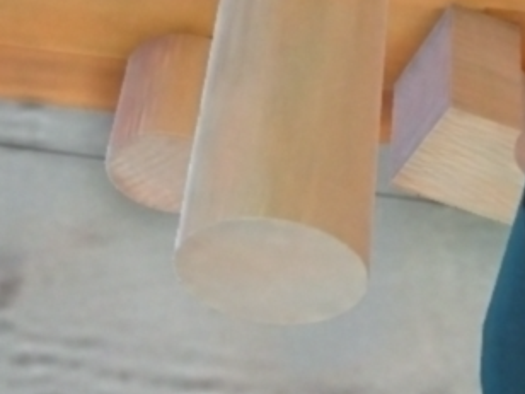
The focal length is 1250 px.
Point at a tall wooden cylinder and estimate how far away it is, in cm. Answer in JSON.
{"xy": [326, 16], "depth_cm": 19.3}
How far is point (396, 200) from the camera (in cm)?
28.8
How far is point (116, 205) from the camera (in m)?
0.285
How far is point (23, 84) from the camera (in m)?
0.298
